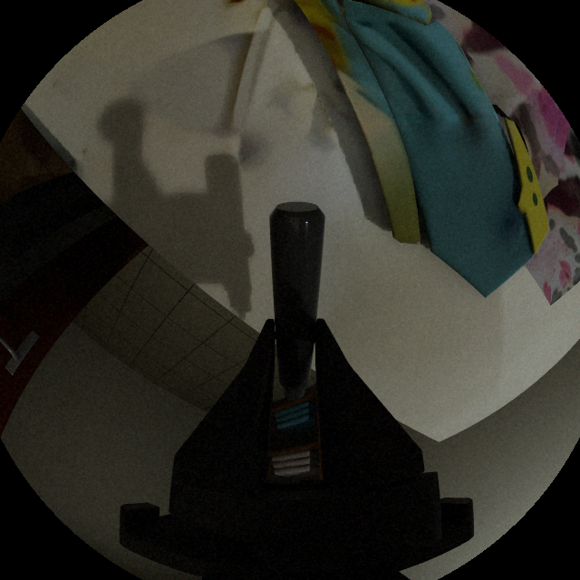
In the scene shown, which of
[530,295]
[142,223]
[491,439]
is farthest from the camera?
[491,439]

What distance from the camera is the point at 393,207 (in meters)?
0.117

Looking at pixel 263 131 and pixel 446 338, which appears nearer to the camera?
pixel 263 131

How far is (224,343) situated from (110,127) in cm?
172.1

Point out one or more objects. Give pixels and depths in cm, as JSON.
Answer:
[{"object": "black marker pen", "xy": [295, 251], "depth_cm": 7.1}]

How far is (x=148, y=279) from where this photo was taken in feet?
4.441

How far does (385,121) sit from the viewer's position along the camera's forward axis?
0.289 feet

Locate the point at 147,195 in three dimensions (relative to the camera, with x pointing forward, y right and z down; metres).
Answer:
(0.134, -0.107, -0.071)

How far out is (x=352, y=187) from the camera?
13.3 cm

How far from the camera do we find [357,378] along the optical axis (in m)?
0.069

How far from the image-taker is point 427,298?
184 millimetres

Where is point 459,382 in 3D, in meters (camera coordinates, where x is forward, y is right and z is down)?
(0.287, 0.294, 0.161)

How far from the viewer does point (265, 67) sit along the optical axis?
8.7cm

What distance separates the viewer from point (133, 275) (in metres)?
1.332

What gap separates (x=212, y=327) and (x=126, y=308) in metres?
0.797

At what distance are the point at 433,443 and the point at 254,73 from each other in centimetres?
200.1

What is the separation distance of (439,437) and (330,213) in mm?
796

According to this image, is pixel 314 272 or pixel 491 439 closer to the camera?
pixel 314 272
